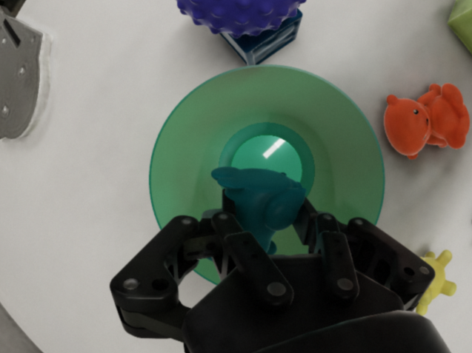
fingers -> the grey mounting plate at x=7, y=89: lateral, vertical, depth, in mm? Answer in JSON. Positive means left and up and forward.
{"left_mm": 341, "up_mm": 110, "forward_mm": 124}

